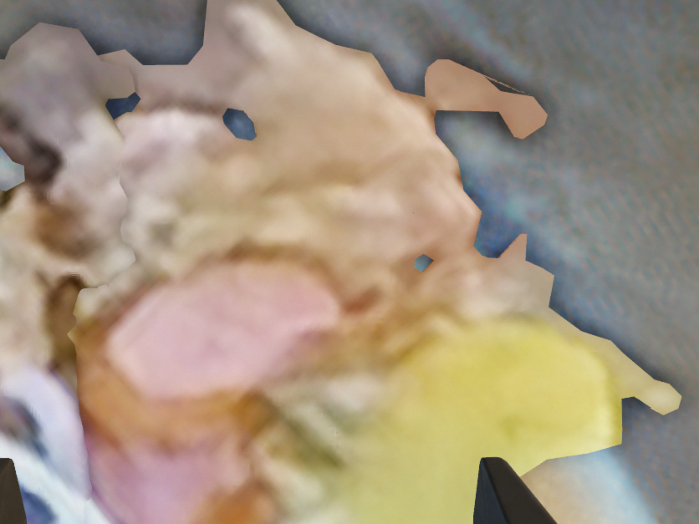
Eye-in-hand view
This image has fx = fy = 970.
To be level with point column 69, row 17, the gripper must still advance 7.4 cm.
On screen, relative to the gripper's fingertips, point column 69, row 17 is higher.
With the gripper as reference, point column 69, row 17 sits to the left.
